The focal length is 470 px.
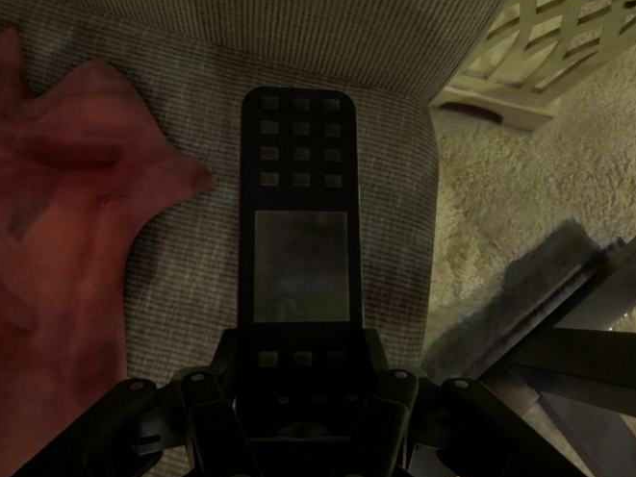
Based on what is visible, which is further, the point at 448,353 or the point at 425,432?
the point at 448,353

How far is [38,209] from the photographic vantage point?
0.37 meters

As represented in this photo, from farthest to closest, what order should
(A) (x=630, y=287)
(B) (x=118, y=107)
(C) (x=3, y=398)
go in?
1. (A) (x=630, y=287)
2. (B) (x=118, y=107)
3. (C) (x=3, y=398)

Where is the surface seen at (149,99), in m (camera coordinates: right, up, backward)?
(-0.150, 0.124, -0.416)

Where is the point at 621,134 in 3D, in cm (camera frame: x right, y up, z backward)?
(60.4, 20.8, -96.1)

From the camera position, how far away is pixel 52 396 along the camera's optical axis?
342 mm

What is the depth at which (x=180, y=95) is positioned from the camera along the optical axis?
1.378 feet

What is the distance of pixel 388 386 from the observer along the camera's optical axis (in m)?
0.15

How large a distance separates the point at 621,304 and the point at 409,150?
559 mm

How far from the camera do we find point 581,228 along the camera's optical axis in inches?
36.11

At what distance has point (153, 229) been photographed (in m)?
0.40

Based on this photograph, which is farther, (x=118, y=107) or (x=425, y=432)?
(x=118, y=107)

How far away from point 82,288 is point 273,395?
0.23 metres

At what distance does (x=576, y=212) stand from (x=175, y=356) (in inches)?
32.56

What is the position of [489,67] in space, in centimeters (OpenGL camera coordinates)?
(30.2, 30.1, -84.2)

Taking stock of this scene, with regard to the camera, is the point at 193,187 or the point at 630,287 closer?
the point at 193,187

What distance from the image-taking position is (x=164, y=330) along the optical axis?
0.39m

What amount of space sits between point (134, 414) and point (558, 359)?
25.45 inches

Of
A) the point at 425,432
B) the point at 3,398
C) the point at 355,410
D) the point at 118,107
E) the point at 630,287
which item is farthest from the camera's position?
the point at 630,287

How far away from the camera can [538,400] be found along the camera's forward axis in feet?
2.46

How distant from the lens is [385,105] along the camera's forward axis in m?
0.45

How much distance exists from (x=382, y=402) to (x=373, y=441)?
0.02m

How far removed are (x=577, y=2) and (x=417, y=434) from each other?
63.6cm
